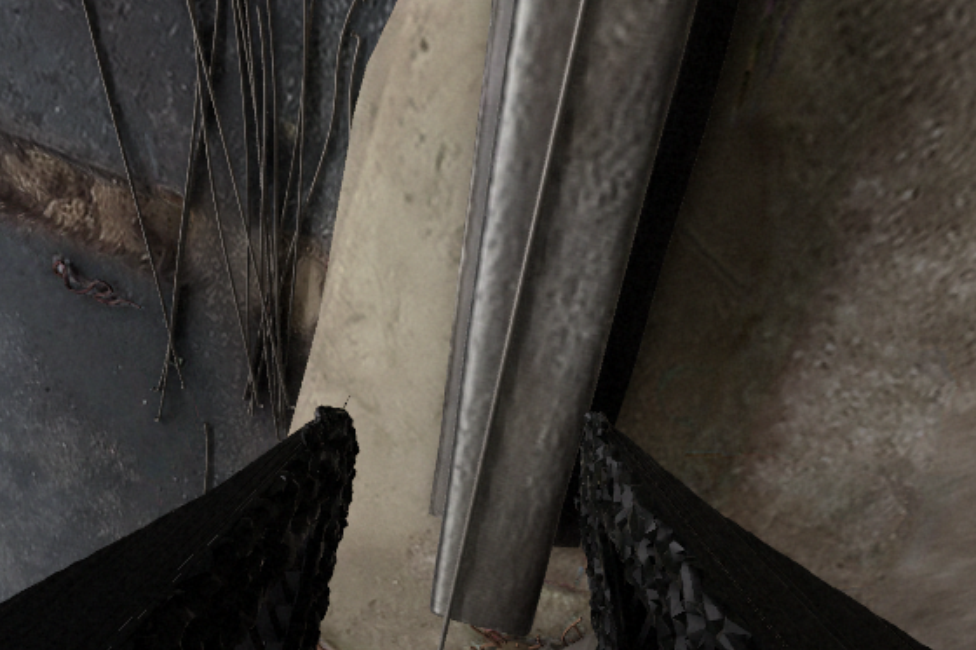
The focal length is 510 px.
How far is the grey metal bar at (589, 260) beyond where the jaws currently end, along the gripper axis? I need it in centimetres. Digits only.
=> 3.4
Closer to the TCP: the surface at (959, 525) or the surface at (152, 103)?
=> surface at (959, 525)
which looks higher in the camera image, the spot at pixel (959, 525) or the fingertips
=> the fingertips
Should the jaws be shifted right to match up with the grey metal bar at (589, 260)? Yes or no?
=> yes
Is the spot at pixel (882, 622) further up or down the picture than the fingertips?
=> down
